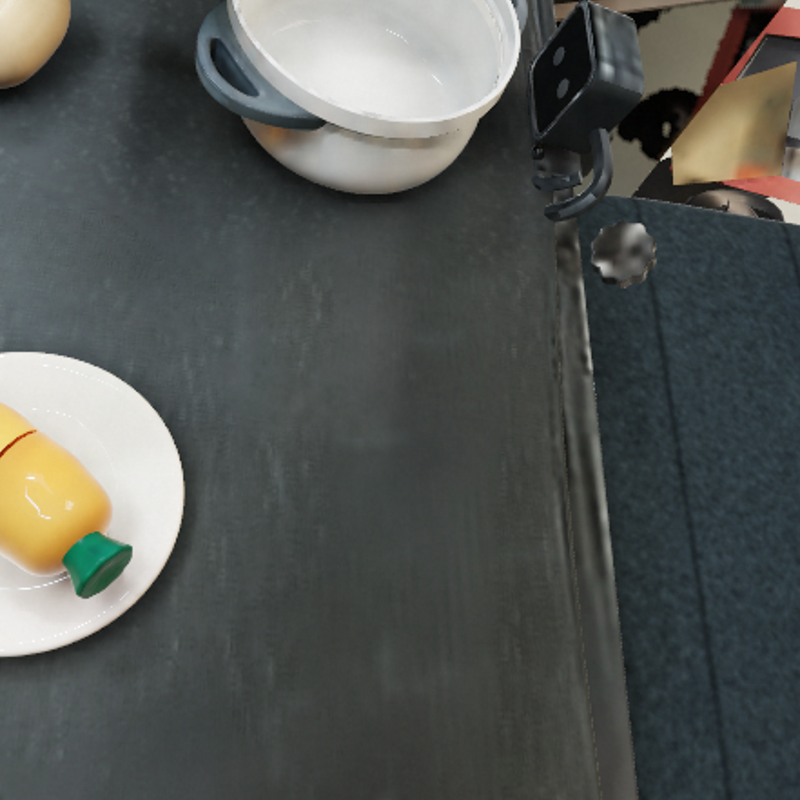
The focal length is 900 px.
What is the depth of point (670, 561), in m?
0.643
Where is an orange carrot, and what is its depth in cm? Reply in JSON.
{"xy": [49, 485], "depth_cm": 25.6}
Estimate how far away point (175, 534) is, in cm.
28.9
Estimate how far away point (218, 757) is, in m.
0.276
